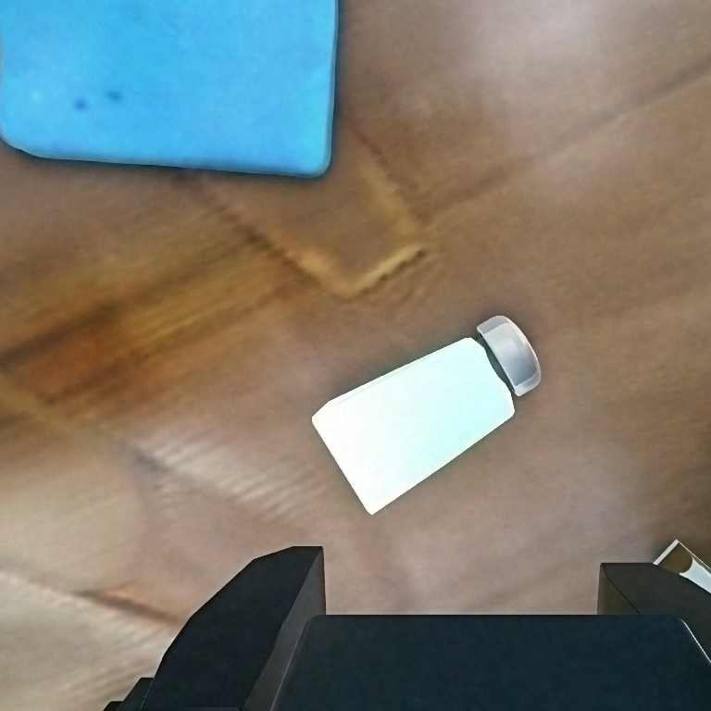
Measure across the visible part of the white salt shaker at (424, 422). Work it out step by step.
Real span ≈ 3.4 cm
Endpoints: (392, 371), (448, 461)
Apparent span = sqrt((448 - 392)^2 + (461 - 371)^2) = 106 px
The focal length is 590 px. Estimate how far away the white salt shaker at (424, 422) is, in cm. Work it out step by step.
Depth = focal length * real span / apparent span = 590 * 3.4 / 106 = 18.9 cm
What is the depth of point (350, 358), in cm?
21.5
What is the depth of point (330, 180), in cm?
20.6
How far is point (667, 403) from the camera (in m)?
0.216
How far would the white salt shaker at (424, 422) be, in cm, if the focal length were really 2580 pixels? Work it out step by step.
Depth = focal length * real span / apparent span = 2580 * 3.4 / 106 = 82.8 cm
